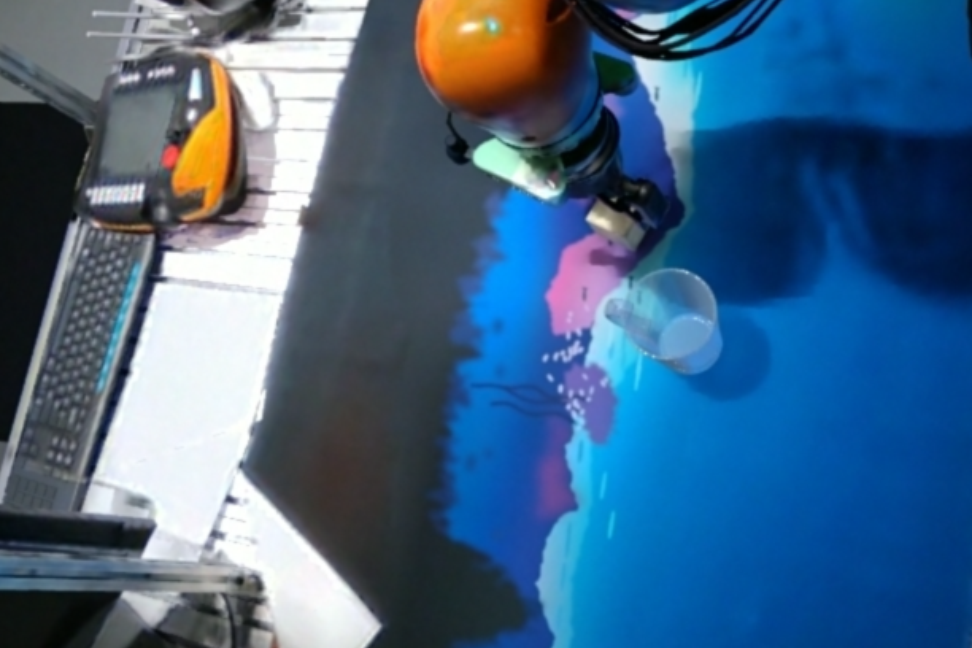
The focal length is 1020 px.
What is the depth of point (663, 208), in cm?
100.5
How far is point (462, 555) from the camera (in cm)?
114.0
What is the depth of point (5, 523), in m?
0.958
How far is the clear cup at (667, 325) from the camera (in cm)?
97.7
